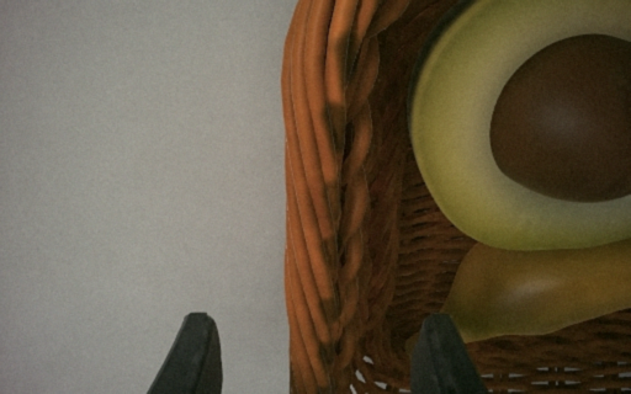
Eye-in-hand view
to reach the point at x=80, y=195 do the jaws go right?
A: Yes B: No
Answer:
B
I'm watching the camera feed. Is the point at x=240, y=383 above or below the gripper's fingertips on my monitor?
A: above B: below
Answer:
B
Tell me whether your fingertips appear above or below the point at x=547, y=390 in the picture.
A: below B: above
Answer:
B
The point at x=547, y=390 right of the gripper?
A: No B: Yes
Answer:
B
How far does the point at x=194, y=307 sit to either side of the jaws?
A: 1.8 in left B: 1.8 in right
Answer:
A
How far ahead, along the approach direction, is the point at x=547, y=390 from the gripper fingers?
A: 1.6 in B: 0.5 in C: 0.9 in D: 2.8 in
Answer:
C
